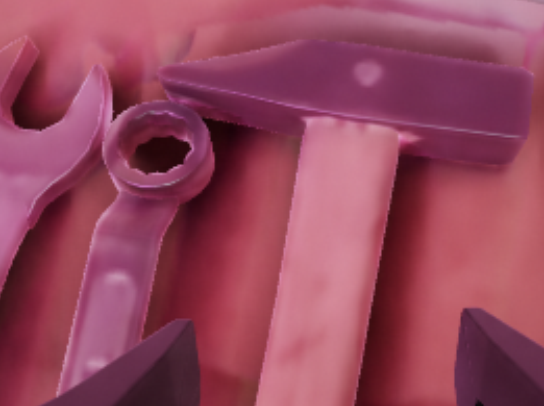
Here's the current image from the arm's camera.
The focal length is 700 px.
Estimate how far from the lens point (480, 34) is. (Unit: metres) Digits only. -> 0.182
What distance is there between point (480, 34) and point (249, 215)? (Unit: metres) Digits only. -> 0.077
Say which is nearer to the lens: point (440, 148) or point (188, 375). -> point (188, 375)
Find how much deeper point (249, 215) is than point (80, 327) in this image. (Unit: metres) Digits only. -> 0.023
depth from camera for point (338, 205)
(Unit: metres) Digits only. -> 0.155
Please report the distance between the lens and point (1, 275). (Unit: metres) Digits only. -> 0.164
Could you work out the distance between point (80, 327) and point (188, 375)? (Unit: metres) Digits only. -> 0.055
